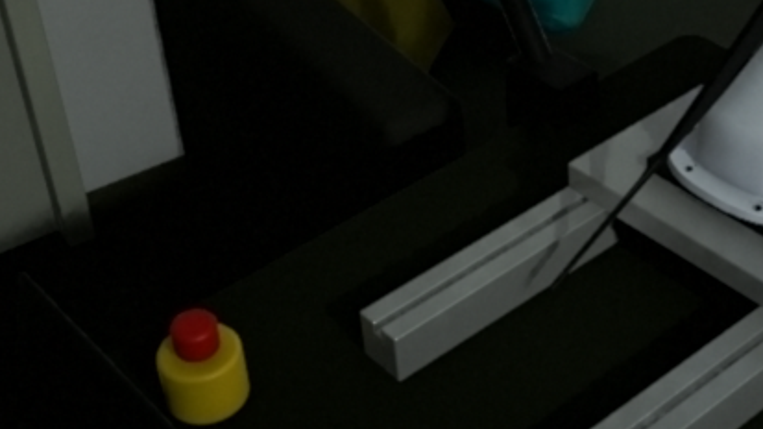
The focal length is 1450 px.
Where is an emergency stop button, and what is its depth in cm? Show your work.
Pixel: (189, 376)
Endpoints: (190, 311), (212, 423)
Size in the image = √((212 − 190)² + (423 − 311)²) = 114 px
Actual size ≈ 9.7 cm
Distance = focal length × actual size / size in the image = 1450 × 9.7 / 114 = 123.4 cm
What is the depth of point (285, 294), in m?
1.360
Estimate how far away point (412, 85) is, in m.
1.823
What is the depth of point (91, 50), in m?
2.424
